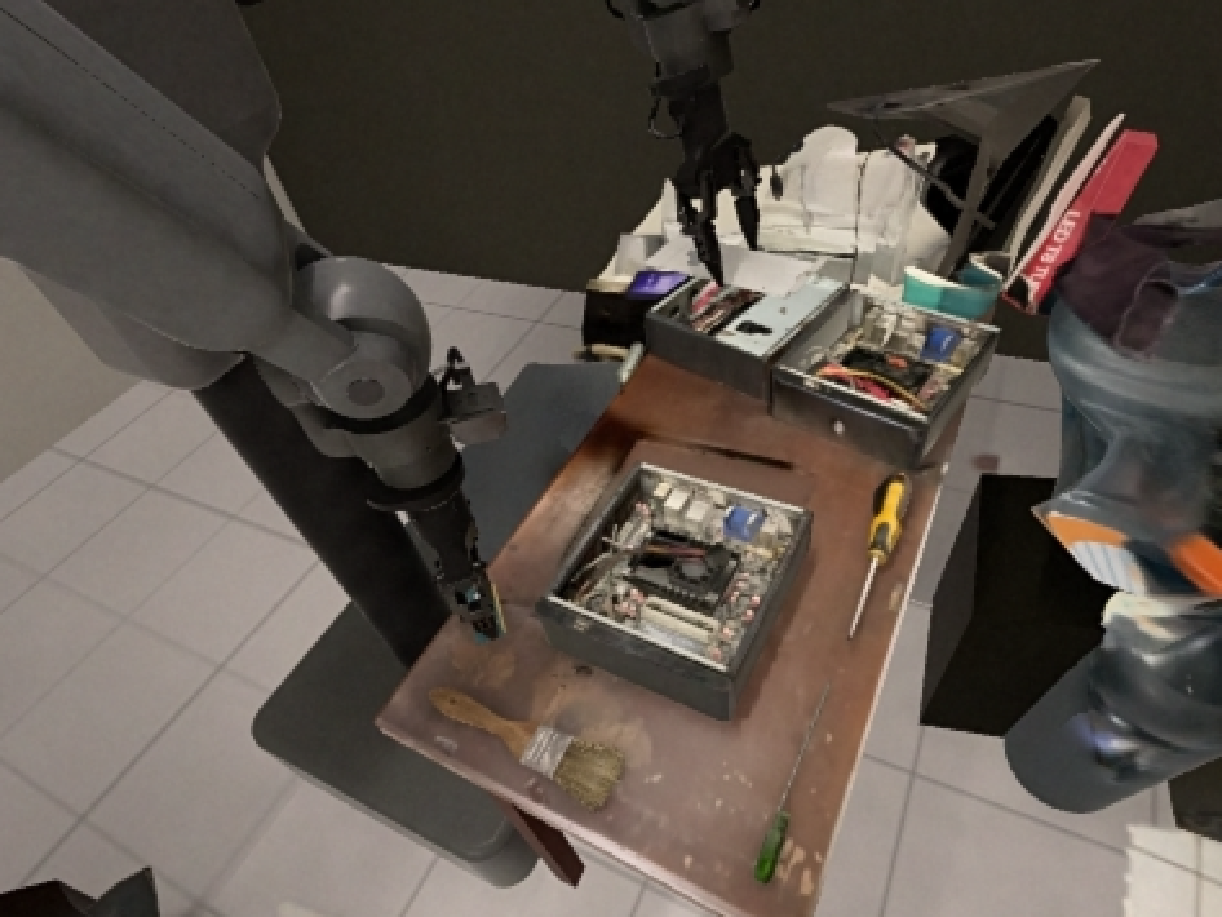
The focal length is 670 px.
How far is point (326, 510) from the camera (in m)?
0.885
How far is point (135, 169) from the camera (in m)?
0.279
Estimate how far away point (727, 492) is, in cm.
67.8
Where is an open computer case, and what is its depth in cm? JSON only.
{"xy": [675, 329], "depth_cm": 88.0}
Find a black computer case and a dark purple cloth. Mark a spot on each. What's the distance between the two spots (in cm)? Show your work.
Black computer case: pixel (722, 621), depth ≈ 63.4 cm
Dark purple cloth: pixel (1094, 280), depth ≈ 79.0 cm
Gap across the image ≈ 60.2 cm
Depth gap = 79.0 - 63.4 = 15.6 cm
Straight-line distance = √(gap across the image² + depth gap²) = √(60.2² + 15.6²) = 62.2 cm
